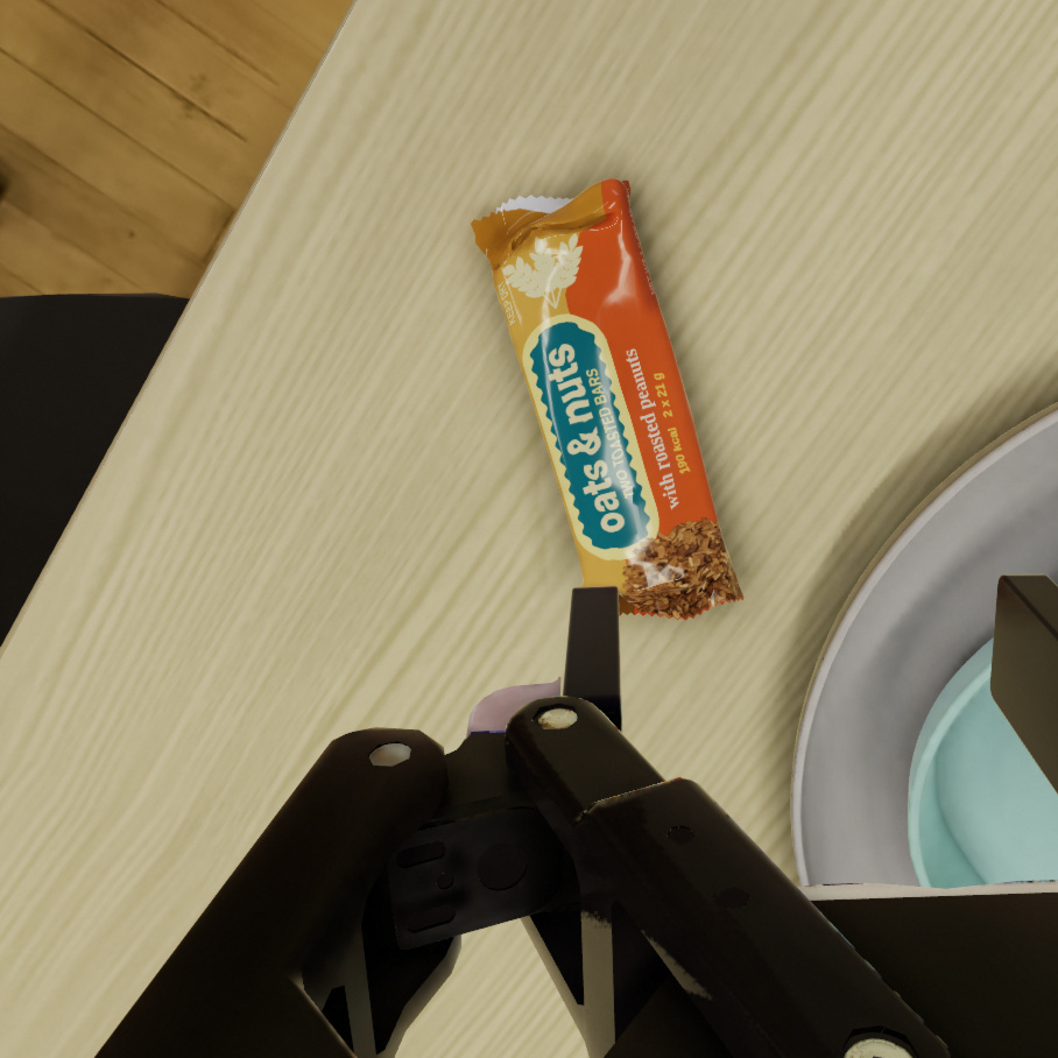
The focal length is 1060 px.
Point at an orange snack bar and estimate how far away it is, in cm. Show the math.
Location: (629, 372)
Edge pixels: (548, 198), (663, 615)
Apparent size = sqrt((663 - 548)^2 + (615 - 198)^2) = 433 px
Real size: about 11.5 cm
Distance from the camera = focal length * real size / apparent size = 1060 * 11.5 / 433 = 28.2 cm
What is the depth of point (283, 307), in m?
0.29
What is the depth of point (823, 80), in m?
0.27
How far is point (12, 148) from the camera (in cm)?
95.7
